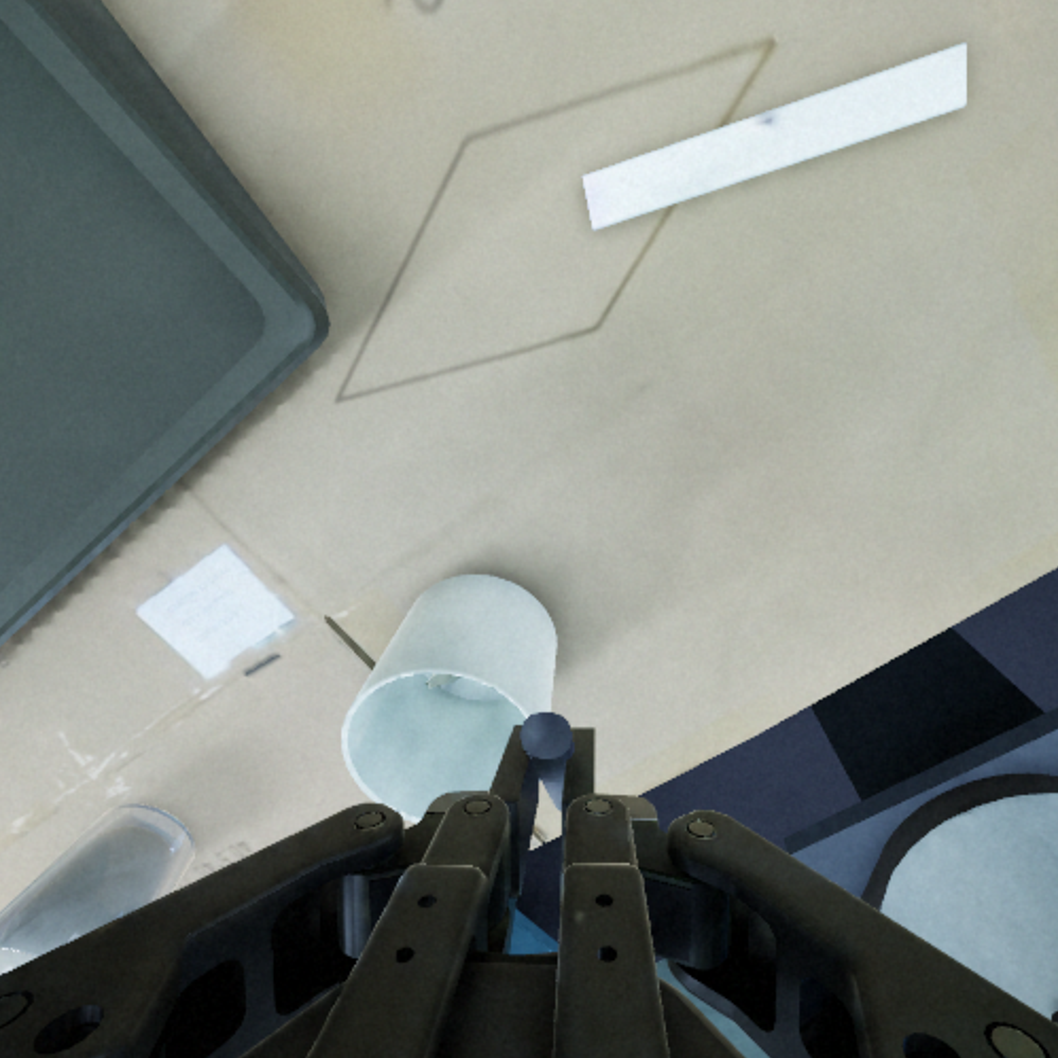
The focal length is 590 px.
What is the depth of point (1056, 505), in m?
0.29
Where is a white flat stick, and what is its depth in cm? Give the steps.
Pixel: (635, 196)
Edge pixels: (587, 200), (966, 74)
Apparent size = sqrt((966 - 587)**2 + (200 - 74)**2) = 399 px
True size ~ 14.9 cm
Depth = focal length * true size / apparent size = 590 * 14.9 / 399 = 22.0 cm
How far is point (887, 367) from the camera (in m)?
0.27
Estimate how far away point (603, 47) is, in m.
0.23
